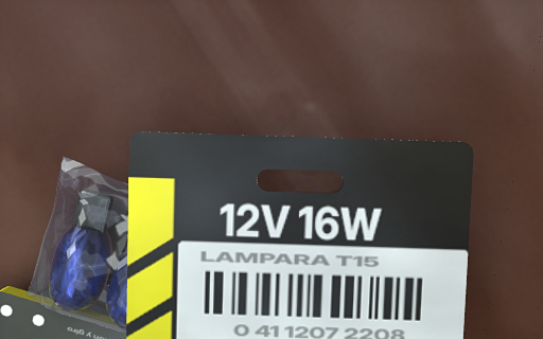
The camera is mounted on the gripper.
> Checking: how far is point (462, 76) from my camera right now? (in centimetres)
12.1 centimetres
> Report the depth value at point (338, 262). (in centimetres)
7.2 centimetres
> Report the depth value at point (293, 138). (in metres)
0.070 metres
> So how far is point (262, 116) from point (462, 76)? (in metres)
0.059 metres
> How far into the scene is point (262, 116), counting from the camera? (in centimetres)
12.3 centimetres
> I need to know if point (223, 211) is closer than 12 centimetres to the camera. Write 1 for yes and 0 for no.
1
